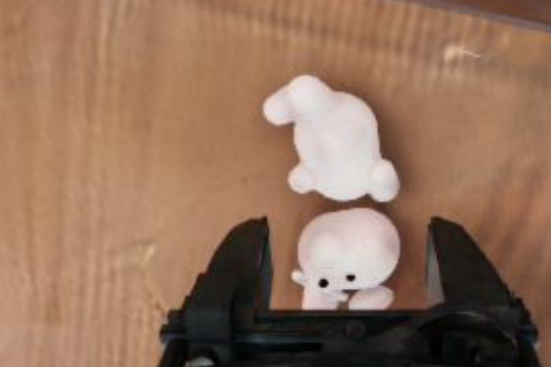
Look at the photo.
Prompt: In image space from the wrist cam, does the gripper go up or down toward the plush animal located at (327, 139)? Tell me briefly.
Response: Nudge it up.

Prompt: Required end-effector translation to the spot at pixel (505, 80)? Roughly is fine. Tell me briefly.
Response: 2 inches to the right, 2 inches up and 2 inches forward.

Prompt: Determine the lateral and vertical displacement of the end effector required to align it with the spot at pixel (541, 278) in the end effector's frame. Roughly is fine. Answer in a sentence.
Response: 3 inches to the right and 2 inches down should do it.

Prompt: Horizontal alignment with the spot at pixel (70, 204) requires moving which way, left or right? Tell me briefly.
Response: For the spot at pixel (70, 204), it's left.

